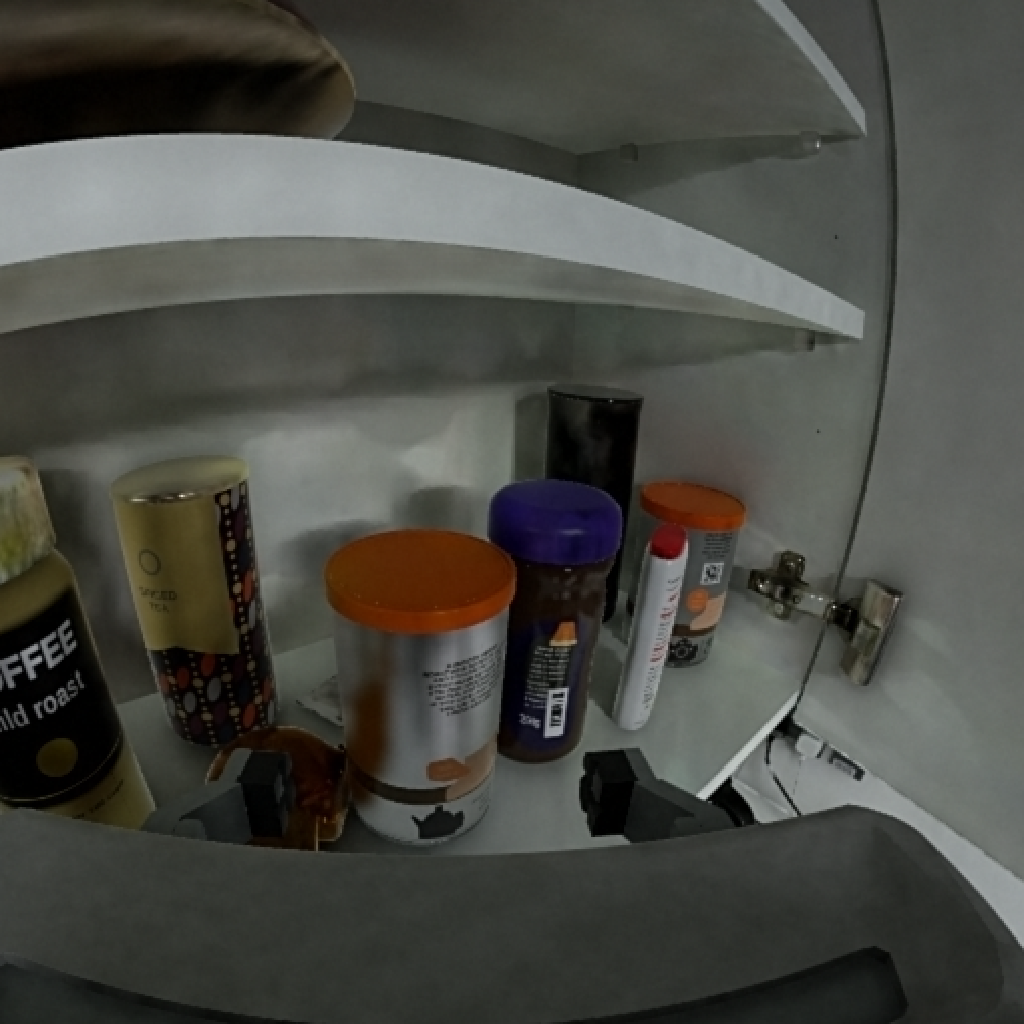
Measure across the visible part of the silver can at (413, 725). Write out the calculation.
Physical size ~ 6.8 cm
Edges: (342, 725), (498, 725)
Size in pixels = 498 - 342 = 156 px
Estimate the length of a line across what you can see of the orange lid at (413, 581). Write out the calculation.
Physical size ~ 7.1 cm
Edges: (324, 581), (514, 581)
Size in pixels = 514 - 324 = 190 px
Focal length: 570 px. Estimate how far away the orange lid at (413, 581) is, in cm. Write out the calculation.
Depth = focal length * physical size / size in pixels = 570 * 7.1 / 190 = 21.3 cm
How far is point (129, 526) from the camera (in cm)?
25.0
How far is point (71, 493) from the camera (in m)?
0.277
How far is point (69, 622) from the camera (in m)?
0.187
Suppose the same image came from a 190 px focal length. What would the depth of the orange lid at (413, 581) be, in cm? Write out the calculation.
Depth = focal length * physical size / size in pixels = 190 * 7.1 / 190 = 7.1 cm
